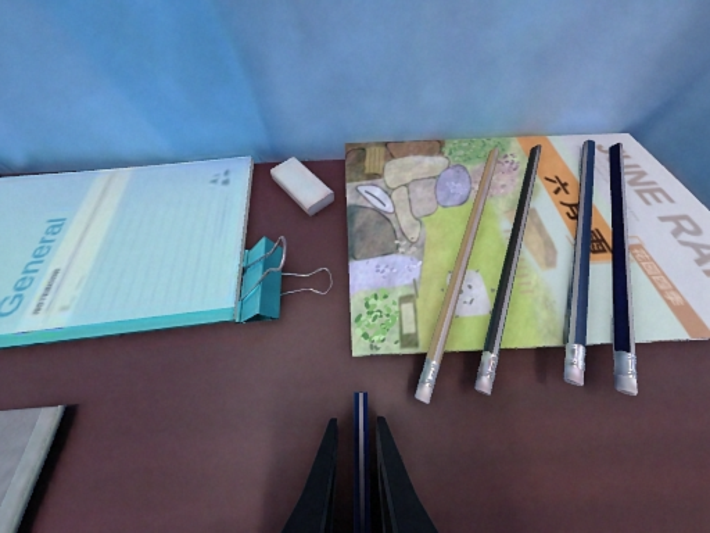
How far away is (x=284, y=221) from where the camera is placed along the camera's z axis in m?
0.168

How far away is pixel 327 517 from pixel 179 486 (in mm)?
77

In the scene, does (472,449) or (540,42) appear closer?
(472,449)

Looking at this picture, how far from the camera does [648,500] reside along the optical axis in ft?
0.329

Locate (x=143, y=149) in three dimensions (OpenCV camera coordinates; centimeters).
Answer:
(-18.5, -10.2, 19.1)

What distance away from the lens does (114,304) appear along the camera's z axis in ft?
0.447

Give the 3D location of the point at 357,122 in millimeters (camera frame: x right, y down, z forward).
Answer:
(2, -117, 178)

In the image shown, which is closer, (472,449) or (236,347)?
(472,449)

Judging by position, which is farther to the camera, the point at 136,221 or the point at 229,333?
the point at 136,221

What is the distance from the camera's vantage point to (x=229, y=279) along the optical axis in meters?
0.142

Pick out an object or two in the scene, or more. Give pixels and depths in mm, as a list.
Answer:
- paper notebook (186,222): 162 mm
- teal binder clip (254,289): 130 mm
- illustrated picture book (395,233): 142 mm
- dark blue striped pencil (578,285): 121 mm
- natural wood pencil (423,393): 100 mm
- dark navy pencil (620,282): 124 mm

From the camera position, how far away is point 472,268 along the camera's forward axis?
0.132m

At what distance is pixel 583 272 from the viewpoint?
0.407 feet

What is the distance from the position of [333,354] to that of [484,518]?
98 mm

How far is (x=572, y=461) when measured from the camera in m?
0.106

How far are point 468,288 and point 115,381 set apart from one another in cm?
20.6

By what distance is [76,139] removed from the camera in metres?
0.178
